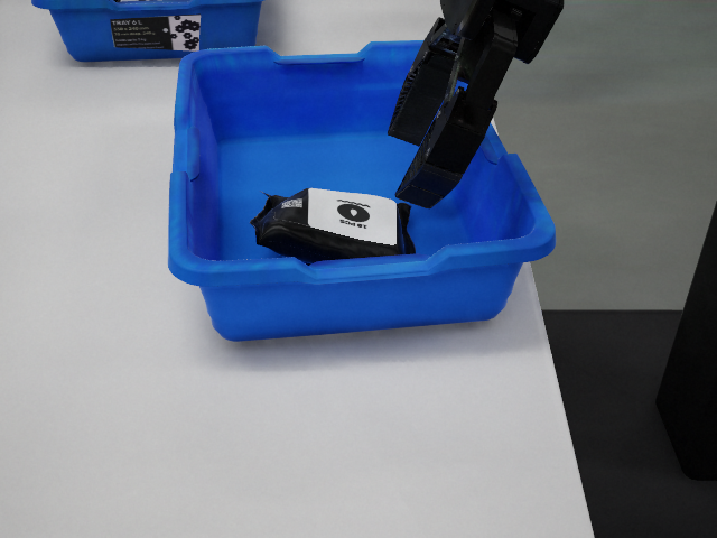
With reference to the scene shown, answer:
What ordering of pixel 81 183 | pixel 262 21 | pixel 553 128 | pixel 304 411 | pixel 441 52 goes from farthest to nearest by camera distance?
pixel 553 128 > pixel 262 21 > pixel 81 183 > pixel 441 52 > pixel 304 411

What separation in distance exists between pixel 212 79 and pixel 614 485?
0.722m

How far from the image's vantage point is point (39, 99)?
0.848 m

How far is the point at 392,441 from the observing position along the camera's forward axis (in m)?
0.504

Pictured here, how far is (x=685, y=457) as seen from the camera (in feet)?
3.675

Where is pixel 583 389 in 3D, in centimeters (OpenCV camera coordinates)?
(31.9, 17.1, 124.8)

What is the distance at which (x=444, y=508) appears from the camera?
0.467 meters

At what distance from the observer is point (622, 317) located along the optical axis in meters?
1.376

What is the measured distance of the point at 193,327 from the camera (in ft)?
1.907

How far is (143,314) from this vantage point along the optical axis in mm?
592

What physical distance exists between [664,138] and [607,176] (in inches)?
11.44

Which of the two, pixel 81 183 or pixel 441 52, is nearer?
pixel 441 52

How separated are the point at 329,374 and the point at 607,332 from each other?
89.5 centimetres

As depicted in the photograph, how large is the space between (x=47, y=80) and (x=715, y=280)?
774 millimetres

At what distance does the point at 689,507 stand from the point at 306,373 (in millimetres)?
733

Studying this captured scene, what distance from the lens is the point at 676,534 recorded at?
41.47 inches

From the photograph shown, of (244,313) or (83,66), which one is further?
(83,66)

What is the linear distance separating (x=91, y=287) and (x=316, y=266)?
0.186 metres

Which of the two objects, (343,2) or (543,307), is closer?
(343,2)

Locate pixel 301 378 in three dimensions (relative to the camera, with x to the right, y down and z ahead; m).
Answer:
(-0.035, 0.068, 0.545)

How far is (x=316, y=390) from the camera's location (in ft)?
1.759

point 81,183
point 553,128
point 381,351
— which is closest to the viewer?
point 381,351

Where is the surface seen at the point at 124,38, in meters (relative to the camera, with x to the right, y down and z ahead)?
(-0.239, -0.235, 0.896)
